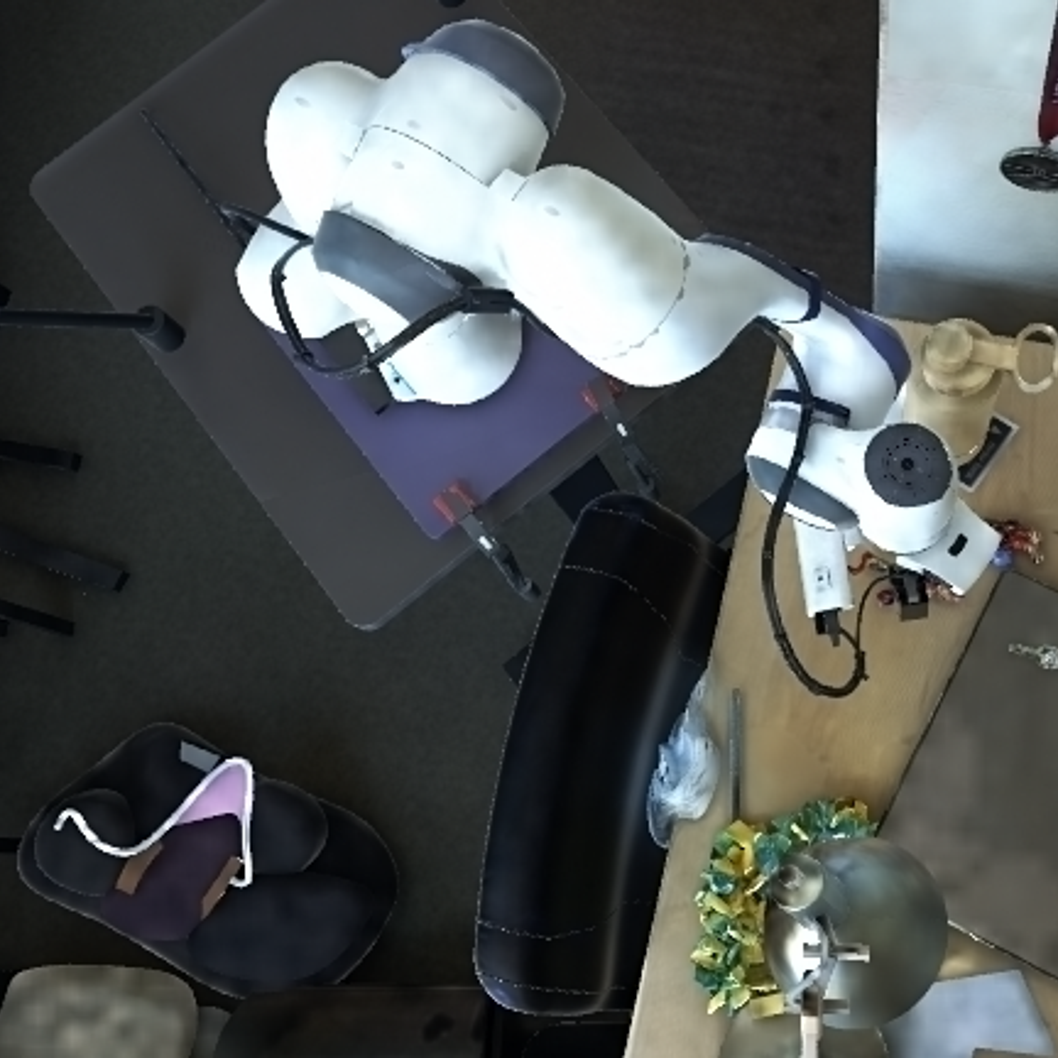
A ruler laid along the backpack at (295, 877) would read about 55 cm.
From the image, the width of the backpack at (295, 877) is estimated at 30 cm.
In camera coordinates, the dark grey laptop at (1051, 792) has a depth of 140 cm.
